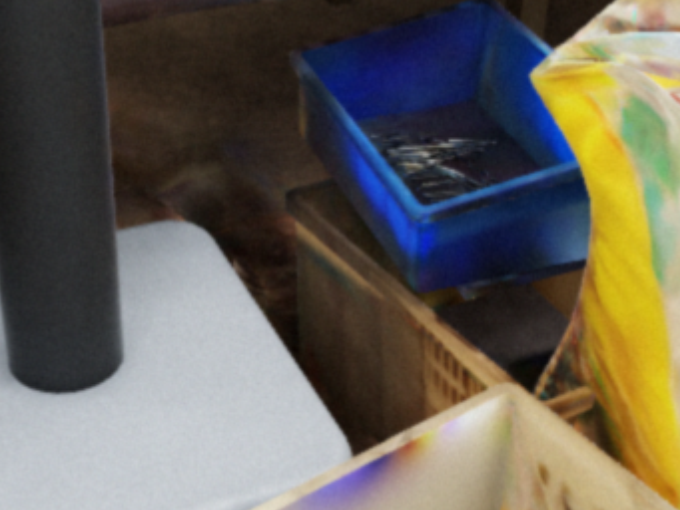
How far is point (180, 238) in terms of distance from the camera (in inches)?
67.58

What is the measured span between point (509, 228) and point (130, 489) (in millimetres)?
515

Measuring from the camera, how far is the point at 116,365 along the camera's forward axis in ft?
4.921

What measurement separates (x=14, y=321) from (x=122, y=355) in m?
0.138

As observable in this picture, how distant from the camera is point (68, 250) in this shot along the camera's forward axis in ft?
4.484

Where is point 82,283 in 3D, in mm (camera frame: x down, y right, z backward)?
(30, -265, -1398)

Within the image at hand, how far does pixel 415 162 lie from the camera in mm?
1755

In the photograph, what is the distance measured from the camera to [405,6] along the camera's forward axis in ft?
9.468

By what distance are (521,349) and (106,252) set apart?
1.984 ft

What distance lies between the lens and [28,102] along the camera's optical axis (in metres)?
1.262

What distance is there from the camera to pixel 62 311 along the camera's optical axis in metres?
1.407

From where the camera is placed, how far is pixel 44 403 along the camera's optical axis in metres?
1.457

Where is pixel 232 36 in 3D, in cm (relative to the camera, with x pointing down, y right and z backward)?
(-44.4, -21.9, -274.7)

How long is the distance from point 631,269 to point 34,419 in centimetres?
63.4

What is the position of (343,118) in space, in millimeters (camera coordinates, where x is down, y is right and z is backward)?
(-166, 5, -1648)

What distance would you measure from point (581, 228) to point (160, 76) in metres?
1.225

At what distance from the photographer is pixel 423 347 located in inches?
62.93
